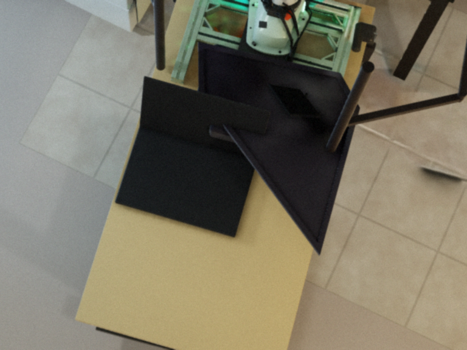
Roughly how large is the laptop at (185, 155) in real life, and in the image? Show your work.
Actual size: about 37.1 cm
Edge pixels: (134, 141), (253, 174)
Apparent size = sqrt((253 - 134)^2 + (174 - 141)^2) = 123 px
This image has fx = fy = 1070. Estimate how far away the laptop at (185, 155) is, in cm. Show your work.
Distance = focal length * actual size / apparent size = 1070 * 37.1 / 123 = 322.7 cm
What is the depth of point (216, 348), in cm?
306.8
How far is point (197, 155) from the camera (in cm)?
321.0
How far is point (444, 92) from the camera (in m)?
4.073
